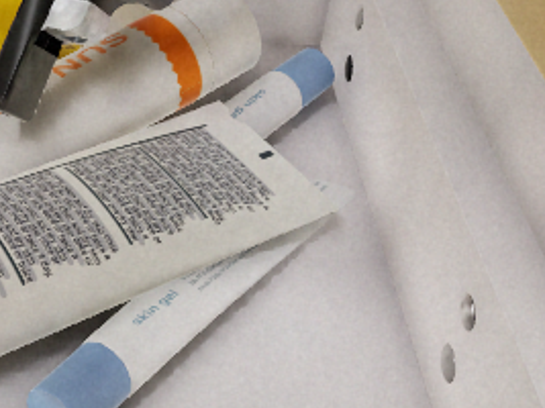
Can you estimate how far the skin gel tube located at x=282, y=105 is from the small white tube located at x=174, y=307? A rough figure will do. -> 10 centimeters
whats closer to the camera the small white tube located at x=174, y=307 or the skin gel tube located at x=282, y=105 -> the small white tube
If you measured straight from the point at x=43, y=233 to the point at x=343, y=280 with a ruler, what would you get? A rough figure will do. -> 9 centimeters
